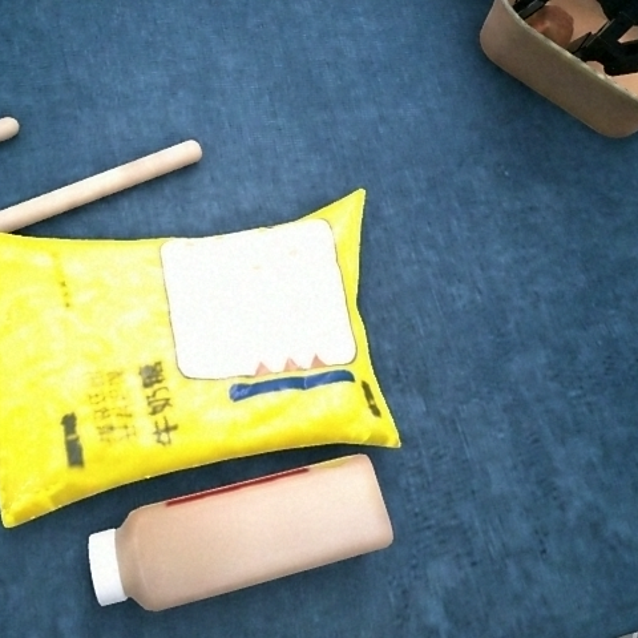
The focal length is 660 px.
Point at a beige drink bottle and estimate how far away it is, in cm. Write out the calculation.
Pixel: (173, 565)
Edge pixels: (118, 567), (382, 497)
Size in pixels = sqrt((382 - 118)^2 + (567 - 497)^2) = 273 px
Physical size: about 14.9 cm
Depth = focal length * physical size / size in pixels = 660 * 14.9 / 273 = 36.0 cm
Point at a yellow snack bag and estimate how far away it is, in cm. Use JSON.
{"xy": [212, 330], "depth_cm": 39.3}
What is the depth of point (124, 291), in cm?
39.7
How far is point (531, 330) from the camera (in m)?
0.475
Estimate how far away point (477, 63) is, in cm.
52.5
